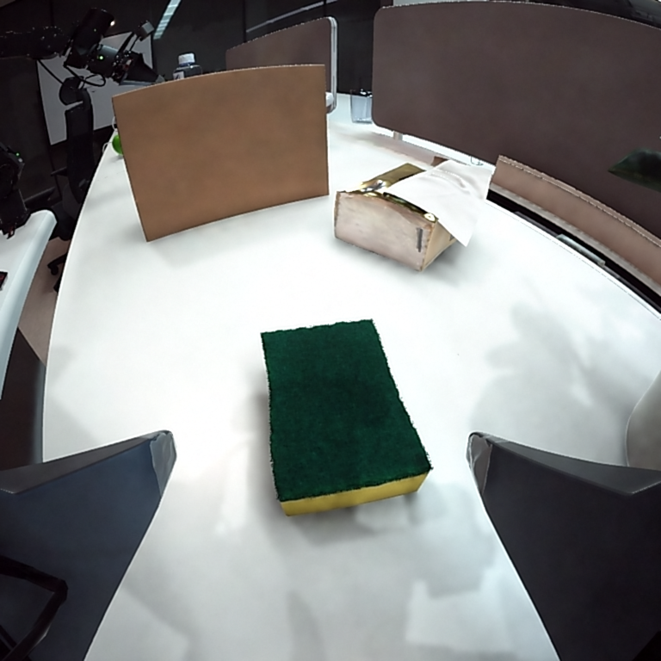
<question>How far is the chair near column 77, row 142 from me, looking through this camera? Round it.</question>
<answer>The distance from the camera to the chair near column 77, row 142 is 120 centimetres.</answer>
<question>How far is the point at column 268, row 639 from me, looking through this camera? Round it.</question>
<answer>The distance from the camera to the point at column 268, row 639 is 10 centimetres.</answer>
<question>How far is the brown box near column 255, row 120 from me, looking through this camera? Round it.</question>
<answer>The distance from the camera to the brown box near column 255, row 120 is 32 centimetres.</answer>
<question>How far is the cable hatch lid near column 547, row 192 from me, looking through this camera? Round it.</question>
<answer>The distance from the camera to the cable hatch lid near column 547, row 192 is 42 centimetres.</answer>
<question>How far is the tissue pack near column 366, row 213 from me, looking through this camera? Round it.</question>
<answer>The distance from the camera to the tissue pack near column 366, row 213 is 30 centimetres.</answer>
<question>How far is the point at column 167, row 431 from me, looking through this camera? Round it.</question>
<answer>The distance from the camera to the point at column 167, row 431 is 9 centimetres.</answer>
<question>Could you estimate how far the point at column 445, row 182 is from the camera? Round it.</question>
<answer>The point at column 445, row 182 appears at a camera distance of 30 centimetres.</answer>
